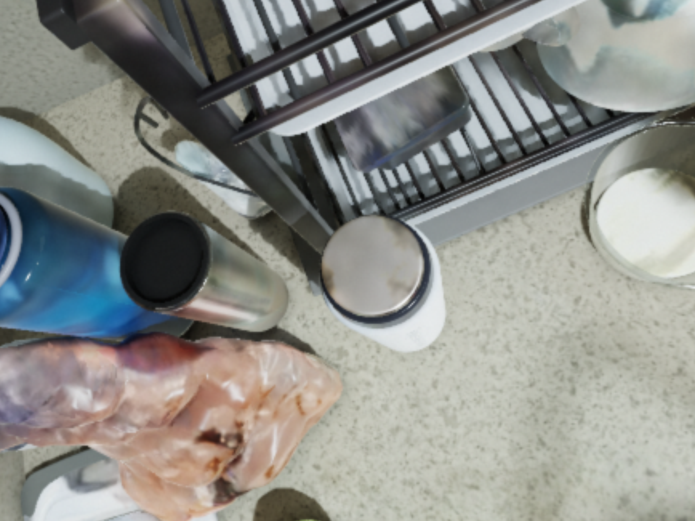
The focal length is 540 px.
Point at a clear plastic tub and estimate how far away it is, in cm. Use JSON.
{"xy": [673, 220], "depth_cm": 44.3}
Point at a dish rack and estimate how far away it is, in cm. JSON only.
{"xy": [74, 15], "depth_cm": 16.0}
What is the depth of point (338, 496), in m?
0.47
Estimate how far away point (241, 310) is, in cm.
43.2
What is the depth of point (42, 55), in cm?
60.1
